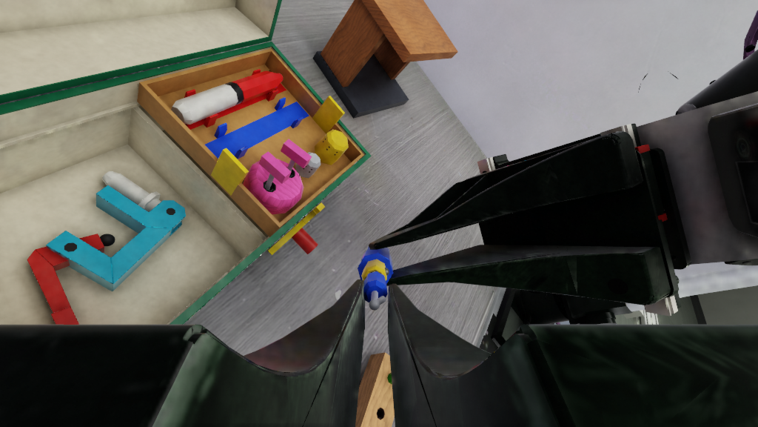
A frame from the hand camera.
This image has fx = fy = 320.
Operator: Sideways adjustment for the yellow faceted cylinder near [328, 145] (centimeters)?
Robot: Left 4.7 centimetres.
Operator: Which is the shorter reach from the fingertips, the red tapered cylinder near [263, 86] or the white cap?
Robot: The white cap.
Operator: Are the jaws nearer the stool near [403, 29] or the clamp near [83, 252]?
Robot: The clamp.
